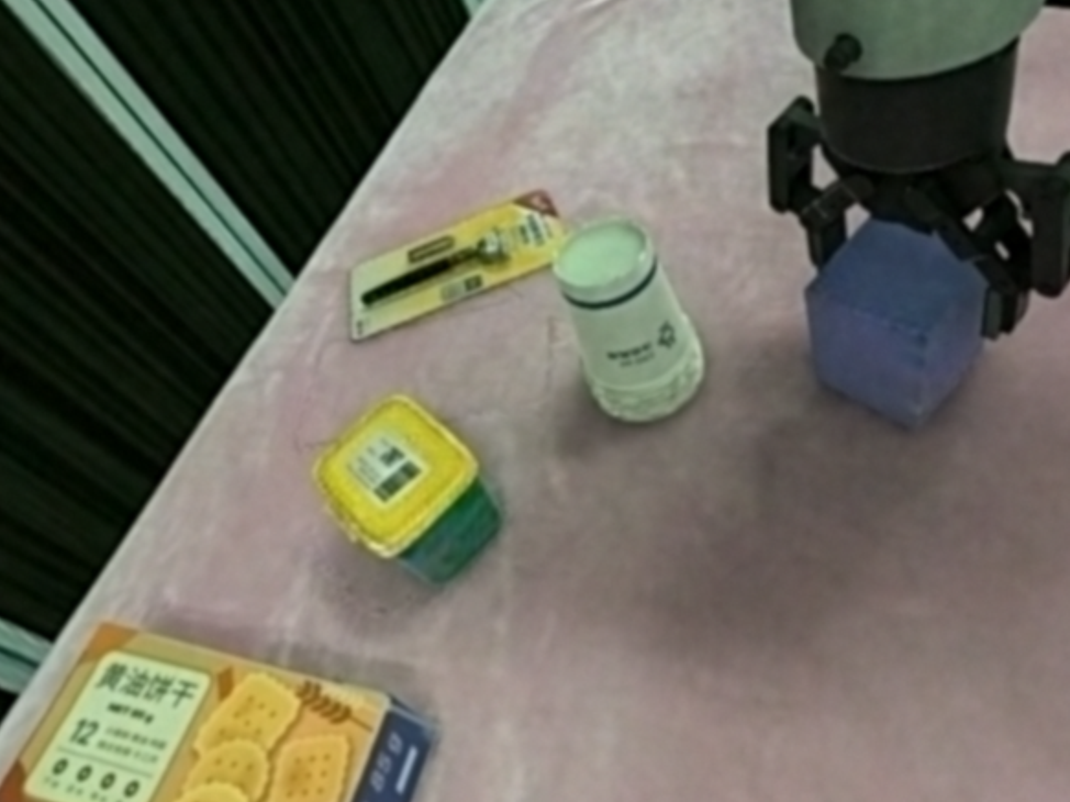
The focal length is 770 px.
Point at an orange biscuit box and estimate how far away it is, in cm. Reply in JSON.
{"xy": [177, 738], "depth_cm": 37.3}
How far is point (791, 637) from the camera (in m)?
0.370
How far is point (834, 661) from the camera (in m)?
0.358
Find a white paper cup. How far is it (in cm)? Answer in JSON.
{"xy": [602, 309], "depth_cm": 41.3}
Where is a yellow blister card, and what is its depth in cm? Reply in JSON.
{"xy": [391, 290], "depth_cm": 61.5}
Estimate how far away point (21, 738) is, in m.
0.465
